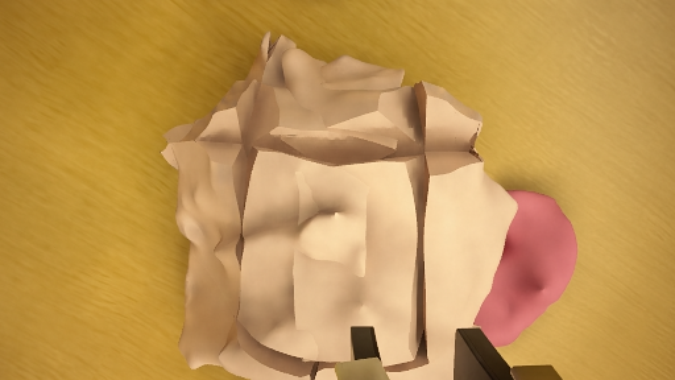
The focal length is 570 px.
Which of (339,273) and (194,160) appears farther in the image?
(194,160)

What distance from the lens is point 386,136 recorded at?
25.4cm

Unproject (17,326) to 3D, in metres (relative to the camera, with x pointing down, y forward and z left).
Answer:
(0.087, 0.366, 0.204)

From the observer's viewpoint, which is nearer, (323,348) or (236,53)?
(323,348)

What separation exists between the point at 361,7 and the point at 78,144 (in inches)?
7.38

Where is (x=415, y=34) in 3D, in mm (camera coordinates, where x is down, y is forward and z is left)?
(-92, 339, -46)

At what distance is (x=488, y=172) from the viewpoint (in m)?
0.359

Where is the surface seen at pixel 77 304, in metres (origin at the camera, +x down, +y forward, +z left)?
(0.072, 0.364, 0.165)

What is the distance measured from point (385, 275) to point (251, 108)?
0.105m

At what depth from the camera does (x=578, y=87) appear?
35.0cm

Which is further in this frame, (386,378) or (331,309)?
(331,309)

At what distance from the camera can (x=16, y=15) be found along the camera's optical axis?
0.327 metres

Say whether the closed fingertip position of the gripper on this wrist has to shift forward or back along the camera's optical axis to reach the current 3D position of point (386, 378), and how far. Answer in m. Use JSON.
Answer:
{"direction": "back", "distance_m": 0.054}

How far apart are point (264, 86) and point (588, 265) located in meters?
0.244

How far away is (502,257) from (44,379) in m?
0.304

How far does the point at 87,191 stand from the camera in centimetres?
35.0

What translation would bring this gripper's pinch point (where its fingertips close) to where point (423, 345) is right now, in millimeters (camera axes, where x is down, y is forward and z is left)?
(17, 77, -14)

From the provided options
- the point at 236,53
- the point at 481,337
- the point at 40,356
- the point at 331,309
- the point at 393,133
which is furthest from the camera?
the point at 40,356

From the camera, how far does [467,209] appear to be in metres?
0.241

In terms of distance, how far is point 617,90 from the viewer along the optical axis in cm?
35.2

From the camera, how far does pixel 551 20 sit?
1.120ft

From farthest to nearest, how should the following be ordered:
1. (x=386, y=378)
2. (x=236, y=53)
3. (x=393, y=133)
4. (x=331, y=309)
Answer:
(x=236, y=53)
(x=393, y=133)
(x=331, y=309)
(x=386, y=378)

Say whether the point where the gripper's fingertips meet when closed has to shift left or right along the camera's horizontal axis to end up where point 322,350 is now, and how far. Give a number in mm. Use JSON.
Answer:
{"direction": "left", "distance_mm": 29}

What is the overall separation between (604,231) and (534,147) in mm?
74

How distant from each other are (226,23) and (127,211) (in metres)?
0.130

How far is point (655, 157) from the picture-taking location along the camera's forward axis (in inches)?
14.24

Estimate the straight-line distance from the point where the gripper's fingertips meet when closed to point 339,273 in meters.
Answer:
0.070
